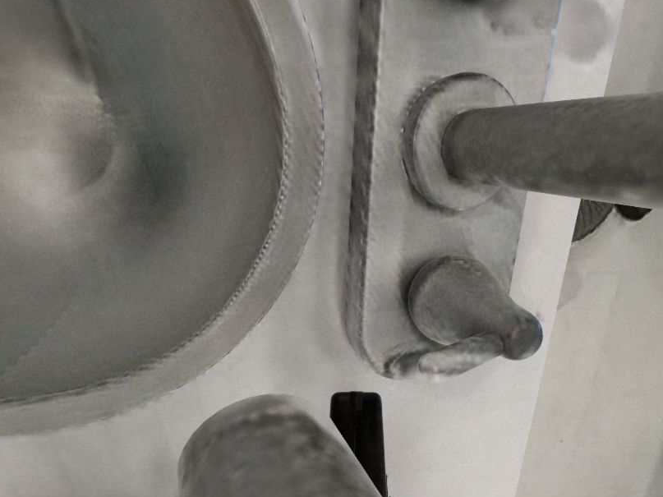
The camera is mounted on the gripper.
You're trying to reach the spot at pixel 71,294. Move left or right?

Left

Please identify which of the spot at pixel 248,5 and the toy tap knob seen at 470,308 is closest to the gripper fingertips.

The toy tap knob seen at 470,308

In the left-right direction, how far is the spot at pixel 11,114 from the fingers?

Left 11.4 centimetres

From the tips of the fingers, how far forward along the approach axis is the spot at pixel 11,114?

8.3 centimetres

